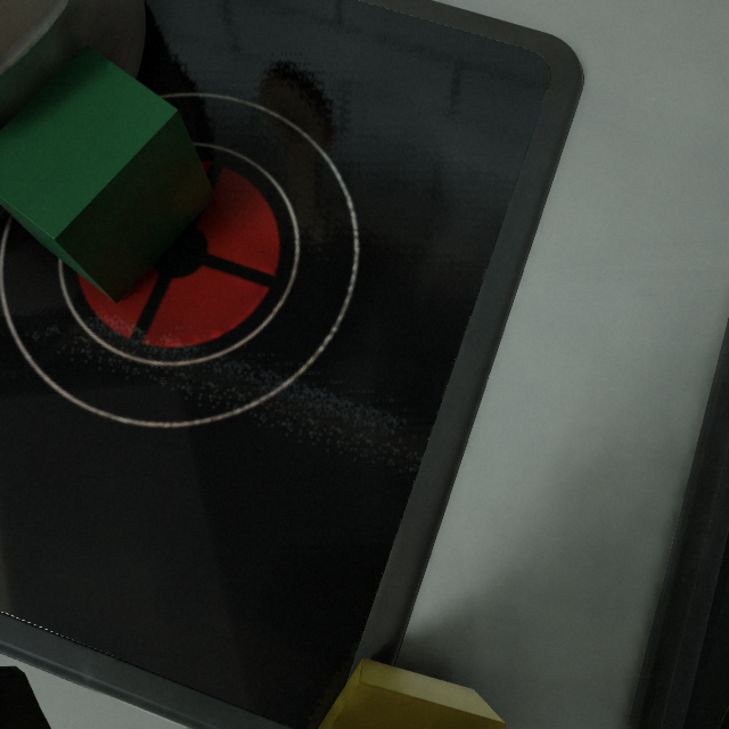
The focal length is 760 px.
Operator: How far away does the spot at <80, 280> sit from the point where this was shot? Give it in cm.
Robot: ~19.0 cm
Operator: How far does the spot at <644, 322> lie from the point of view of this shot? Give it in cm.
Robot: ~18.8 cm
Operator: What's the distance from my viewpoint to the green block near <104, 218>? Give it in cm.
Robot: ~16.1 cm
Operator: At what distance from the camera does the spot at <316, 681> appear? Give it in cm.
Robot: ~16.5 cm
